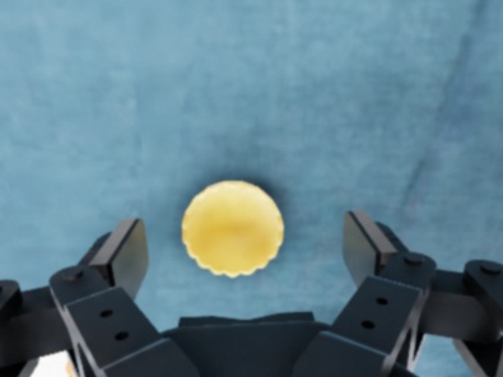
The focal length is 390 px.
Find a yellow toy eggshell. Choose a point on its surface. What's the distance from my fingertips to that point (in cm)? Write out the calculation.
Where the fingertips would meet: pixel (245, 233), depth ~ 15.5 cm
Yellow toy eggshell: pixel (214, 218), depth ~ 19.3 cm
Forward = object depth - fingertip depth = 19.3 - 15.5 = 3.8 cm
Right of the fingertips ~ -1.7 cm
Down from the fingertips ~ -0.4 cm
Distance = sqrt(forward**2 + right**2 + down**2) = sqrt(3.8**2 + (-1.7)**2 + (-0.4)**2) = 4.2 cm
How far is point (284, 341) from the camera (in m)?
0.081
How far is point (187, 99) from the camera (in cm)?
17.6
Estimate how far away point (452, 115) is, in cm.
18.3
